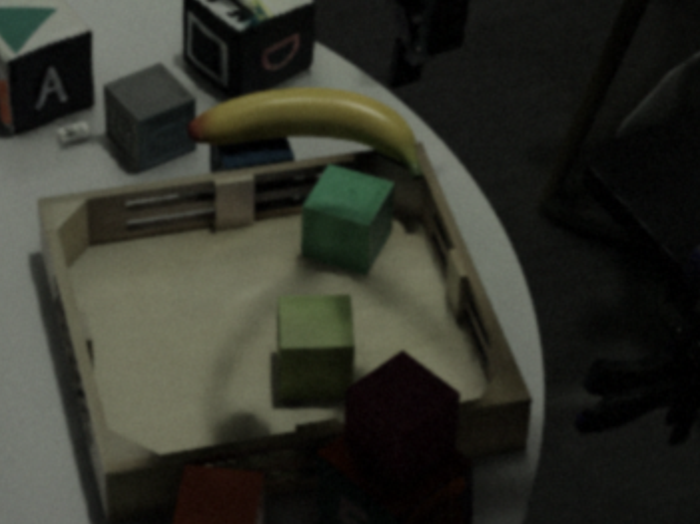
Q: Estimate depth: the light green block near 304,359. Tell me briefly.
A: 5.6 ft, roughly.
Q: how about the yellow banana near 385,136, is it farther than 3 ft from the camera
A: yes
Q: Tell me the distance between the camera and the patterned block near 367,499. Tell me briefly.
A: 5.1 ft or so.
